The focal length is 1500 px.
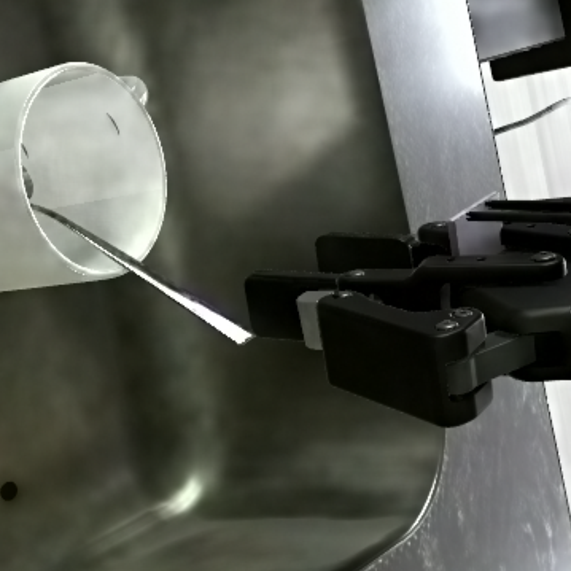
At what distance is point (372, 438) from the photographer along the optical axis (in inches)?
24.55

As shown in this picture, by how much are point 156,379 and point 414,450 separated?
0.13m

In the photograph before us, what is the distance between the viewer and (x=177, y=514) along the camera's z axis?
651 millimetres

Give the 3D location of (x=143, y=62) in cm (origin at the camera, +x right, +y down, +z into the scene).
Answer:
(-6.2, -9.7, 65.1)

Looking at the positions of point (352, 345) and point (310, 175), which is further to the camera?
point (310, 175)

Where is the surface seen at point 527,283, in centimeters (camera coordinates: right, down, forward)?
(6.9, 0.0, 44.0)

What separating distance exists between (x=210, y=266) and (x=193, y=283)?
13 millimetres

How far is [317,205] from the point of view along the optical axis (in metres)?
0.62

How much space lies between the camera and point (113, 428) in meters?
0.65

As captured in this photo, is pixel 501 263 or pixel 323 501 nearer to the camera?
pixel 501 263

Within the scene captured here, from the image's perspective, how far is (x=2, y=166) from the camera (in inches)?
19.87

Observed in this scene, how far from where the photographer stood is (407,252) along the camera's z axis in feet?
1.65

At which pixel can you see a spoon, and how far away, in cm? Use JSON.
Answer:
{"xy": [113, 253], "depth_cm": 54.0}

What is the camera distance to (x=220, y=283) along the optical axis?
0.66 metres

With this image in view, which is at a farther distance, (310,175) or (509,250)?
(310,175)

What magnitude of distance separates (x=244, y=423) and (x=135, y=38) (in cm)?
17.6

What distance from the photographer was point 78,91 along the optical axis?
1.824 feet

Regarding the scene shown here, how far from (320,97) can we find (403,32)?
4.3 centimetres
